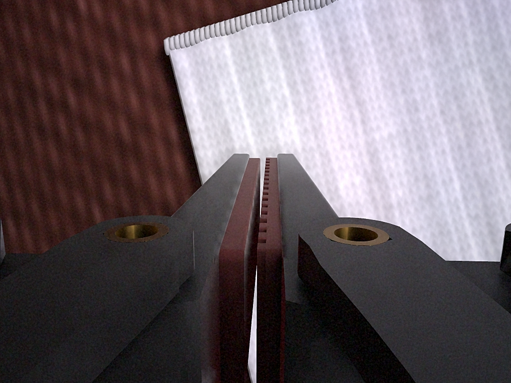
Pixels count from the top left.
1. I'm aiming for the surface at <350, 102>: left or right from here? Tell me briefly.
Right, as far as I can tell.
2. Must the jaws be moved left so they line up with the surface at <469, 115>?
No
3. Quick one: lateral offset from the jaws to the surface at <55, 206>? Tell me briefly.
Close to 77 mm to the left.
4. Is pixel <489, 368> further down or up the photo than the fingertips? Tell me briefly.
Pixel <489, 368> is further down in the photo.
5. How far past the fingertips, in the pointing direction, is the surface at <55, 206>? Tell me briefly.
Around 36 mm to go.
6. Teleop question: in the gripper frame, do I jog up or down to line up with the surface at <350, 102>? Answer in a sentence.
Move the gripper up.
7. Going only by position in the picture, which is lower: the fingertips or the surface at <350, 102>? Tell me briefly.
The fingertips are lower in the picture.
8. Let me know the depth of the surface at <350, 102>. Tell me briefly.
143 mm or so.
